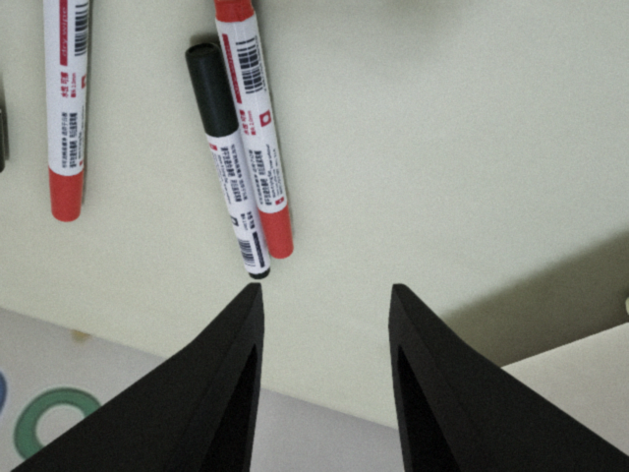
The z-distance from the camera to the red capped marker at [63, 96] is 204 mm.
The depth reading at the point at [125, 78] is 212 mm.
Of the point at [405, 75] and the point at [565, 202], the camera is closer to the point at [405, 75].
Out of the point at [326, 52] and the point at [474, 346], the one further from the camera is the point at [474, 346].
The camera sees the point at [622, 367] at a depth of 228 mm.
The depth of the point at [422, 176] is 238 mm.
